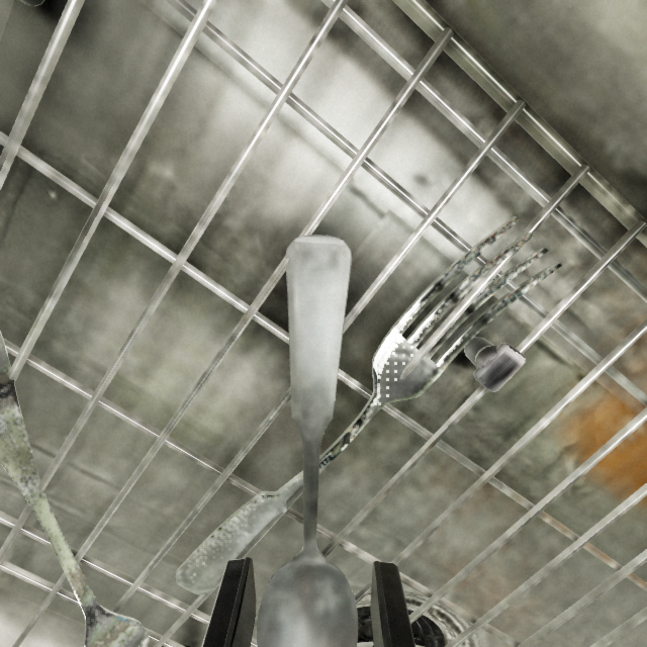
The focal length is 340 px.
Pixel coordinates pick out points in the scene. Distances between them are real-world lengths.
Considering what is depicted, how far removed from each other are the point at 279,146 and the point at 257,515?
0.446ft

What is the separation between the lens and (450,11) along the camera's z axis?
0.307ft

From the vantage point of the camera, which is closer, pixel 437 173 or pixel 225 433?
pixel 437 173

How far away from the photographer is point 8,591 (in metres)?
0.184

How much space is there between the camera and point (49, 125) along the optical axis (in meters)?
0.114

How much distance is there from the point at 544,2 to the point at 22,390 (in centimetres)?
22.2

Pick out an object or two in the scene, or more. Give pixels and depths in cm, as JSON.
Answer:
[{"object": "fork", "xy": [392, 390], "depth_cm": 11.7}, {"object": "sink grid", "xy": [487, 373], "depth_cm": 11.6}, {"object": "spoon", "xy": [318, 593], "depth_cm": 14.5}]

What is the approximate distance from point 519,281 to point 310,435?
0.314ft

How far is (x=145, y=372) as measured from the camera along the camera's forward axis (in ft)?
0.476

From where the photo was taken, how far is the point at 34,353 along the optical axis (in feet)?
0.467

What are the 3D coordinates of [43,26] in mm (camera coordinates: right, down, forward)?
(-85, -91, 105)

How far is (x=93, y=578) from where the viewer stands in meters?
0.183

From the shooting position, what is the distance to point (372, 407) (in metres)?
0.117

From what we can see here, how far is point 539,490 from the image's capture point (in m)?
0.164

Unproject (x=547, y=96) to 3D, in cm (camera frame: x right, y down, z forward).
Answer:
(6.4, -6.5, 9.9)

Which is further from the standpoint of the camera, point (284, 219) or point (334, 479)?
point (334, 479)

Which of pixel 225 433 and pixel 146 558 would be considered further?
pixel 146 558

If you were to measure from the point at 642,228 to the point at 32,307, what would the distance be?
215 mm
